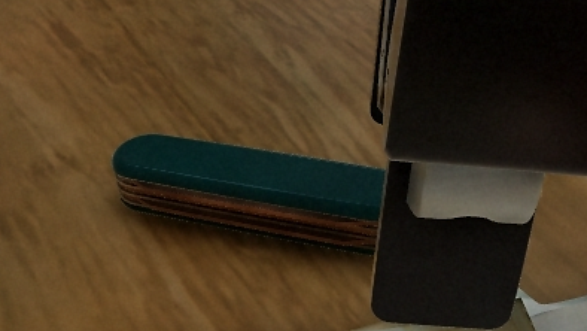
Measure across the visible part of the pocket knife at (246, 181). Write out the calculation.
True size ≈ 2.3 cm
Edge pixels: (239, 230), (252, 147)
Size in the image = √((252 - 239)² + (230 - 147)²) = 84 px
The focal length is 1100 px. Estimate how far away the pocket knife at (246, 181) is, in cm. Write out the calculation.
Depth = focal length × true size / size in the image = 1100 × 2.3 / 84 = 30.1 cm
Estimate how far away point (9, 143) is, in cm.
34.7
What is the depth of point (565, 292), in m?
0.260
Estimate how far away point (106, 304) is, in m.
0.277
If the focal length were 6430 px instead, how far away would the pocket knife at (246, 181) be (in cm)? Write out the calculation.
Depth = focal length × true size / size in the image = 6430 × 2.3 / 84 = 176.1 cm
